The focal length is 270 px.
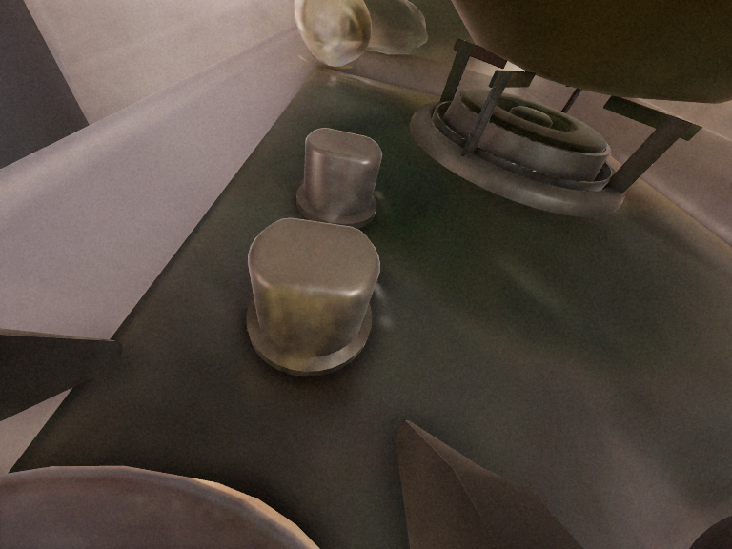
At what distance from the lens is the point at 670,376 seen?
12.5cm

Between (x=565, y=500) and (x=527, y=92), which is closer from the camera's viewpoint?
(x=565, y=500)

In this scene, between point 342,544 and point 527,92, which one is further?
point 527,92

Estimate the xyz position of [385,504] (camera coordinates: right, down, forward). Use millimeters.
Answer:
(5, 63, 74)

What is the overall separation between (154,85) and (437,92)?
0.787 m

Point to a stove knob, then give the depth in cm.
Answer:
[336,159], 12.5 cm

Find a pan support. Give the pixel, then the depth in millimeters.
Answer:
(635,111), 213 millimeters

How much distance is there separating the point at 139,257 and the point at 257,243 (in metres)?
0.084

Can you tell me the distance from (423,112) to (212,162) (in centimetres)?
21.2

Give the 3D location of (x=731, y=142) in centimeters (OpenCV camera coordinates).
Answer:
(39.5, -14.3, 29.0)

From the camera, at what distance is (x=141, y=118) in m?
0.203

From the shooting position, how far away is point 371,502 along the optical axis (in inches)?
2.88

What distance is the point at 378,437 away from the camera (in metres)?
0.084

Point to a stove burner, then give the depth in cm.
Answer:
(523, 121), 23.0 cm

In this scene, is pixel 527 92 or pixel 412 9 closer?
pixel 412 9

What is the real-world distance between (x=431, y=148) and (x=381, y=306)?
18.3cm

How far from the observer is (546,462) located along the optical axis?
8.9 cm

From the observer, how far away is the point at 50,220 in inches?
4.94

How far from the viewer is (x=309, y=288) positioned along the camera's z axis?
71 mm

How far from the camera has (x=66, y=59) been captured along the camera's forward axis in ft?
2.305
